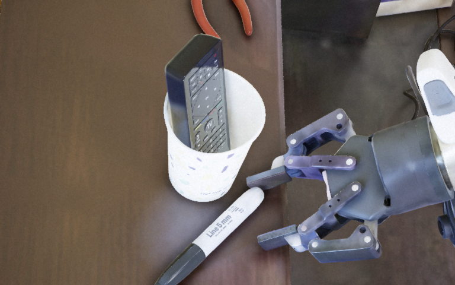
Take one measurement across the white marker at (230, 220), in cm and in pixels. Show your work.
Real span: about 1.7 cm
Edge pixels: (223, 212), (236, 226)
Span in the image = sqrt((236 - 223)^2 + (226 - 212)^2) = 19 px
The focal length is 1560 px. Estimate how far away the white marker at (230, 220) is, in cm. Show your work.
Depth = focal length * real span / span in the image = 1560 * 1.7 / 19 = 139.6 cm
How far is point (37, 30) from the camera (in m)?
1.486
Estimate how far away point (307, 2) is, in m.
1.770
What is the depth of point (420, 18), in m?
1.857
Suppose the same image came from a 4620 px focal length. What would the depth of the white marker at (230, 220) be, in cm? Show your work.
Depth = focal length * real span / span in the image = 4620 * 1.7 / 19 = 413.4 cm
